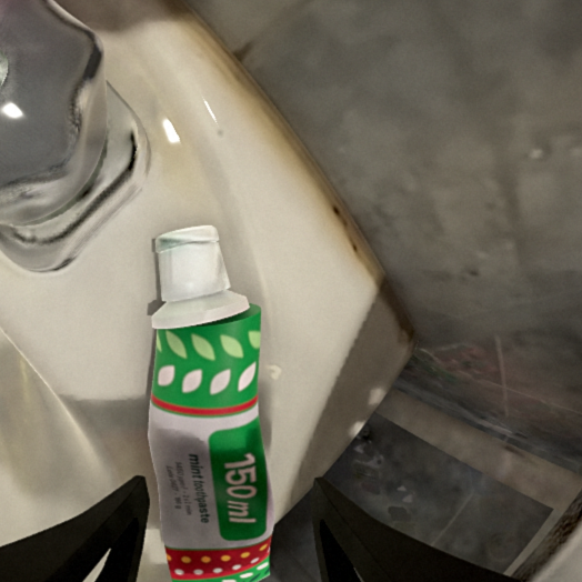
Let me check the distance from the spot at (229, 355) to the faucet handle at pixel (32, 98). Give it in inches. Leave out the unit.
3.0
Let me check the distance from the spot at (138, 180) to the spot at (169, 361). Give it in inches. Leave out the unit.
2.2
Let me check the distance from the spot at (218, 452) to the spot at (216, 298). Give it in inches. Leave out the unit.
1.9
